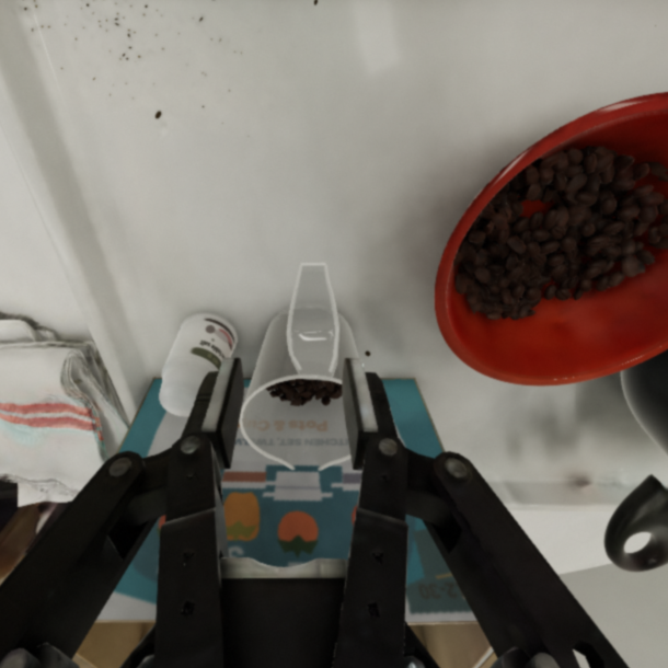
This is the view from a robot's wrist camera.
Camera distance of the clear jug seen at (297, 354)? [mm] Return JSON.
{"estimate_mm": 169}
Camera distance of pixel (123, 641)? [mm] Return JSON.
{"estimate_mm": 253}
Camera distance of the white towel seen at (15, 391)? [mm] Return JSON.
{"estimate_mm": 242}
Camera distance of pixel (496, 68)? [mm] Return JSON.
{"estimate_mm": 173}
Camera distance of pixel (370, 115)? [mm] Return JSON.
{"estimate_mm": 181}
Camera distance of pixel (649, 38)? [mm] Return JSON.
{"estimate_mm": 172}
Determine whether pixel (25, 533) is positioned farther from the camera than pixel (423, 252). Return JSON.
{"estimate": true}
